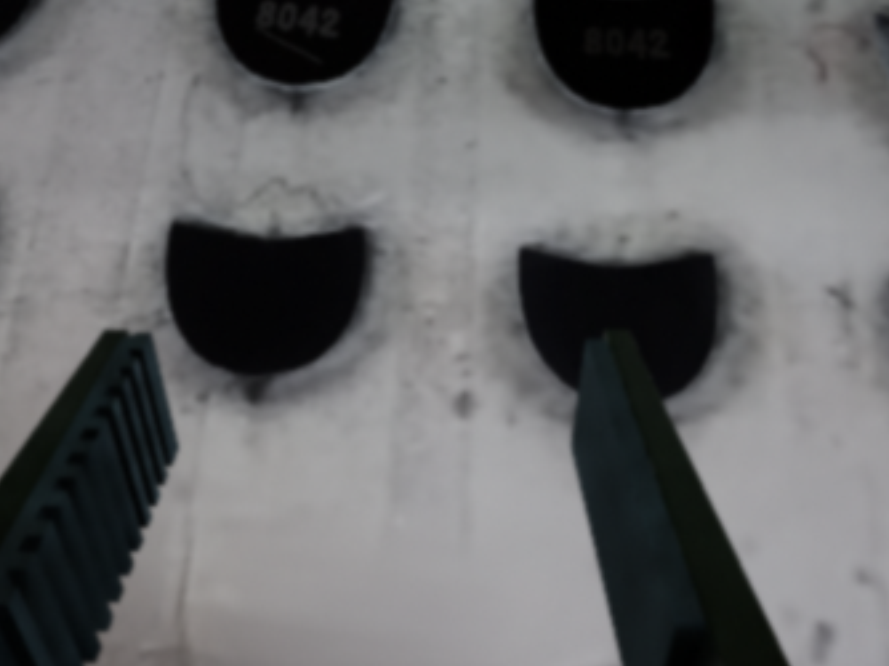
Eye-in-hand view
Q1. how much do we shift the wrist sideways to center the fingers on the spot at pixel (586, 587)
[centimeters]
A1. 4.8 centimeters to the right

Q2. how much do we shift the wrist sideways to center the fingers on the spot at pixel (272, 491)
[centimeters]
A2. 2.9 centimeters to the left

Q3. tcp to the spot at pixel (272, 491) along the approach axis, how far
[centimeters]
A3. 3.8 centimeters

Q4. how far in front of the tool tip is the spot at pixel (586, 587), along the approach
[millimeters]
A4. 22 millimeters

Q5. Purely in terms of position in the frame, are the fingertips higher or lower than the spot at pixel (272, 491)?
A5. higher

